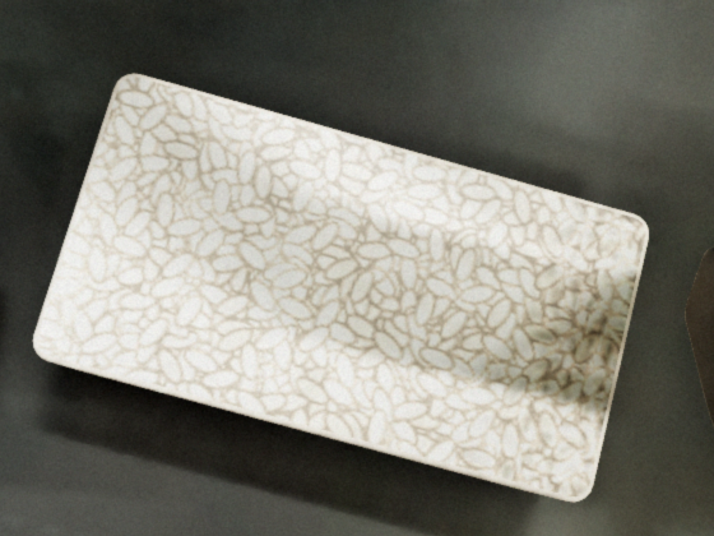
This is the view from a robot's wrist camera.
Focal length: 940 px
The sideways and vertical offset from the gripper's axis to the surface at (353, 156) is 0.0 centimeters to the right and 1.0 centimeters up.
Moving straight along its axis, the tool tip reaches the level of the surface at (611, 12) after 4.5 centimeters.
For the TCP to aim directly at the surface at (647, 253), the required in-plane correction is 4.4 centimeters to the right and 1.2 centimeters down.
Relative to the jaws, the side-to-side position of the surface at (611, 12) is 4.1 centimeters to the right.
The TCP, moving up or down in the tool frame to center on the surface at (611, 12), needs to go 1.8 centimeters up.
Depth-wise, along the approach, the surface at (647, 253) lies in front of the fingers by 2.1 centimeters.
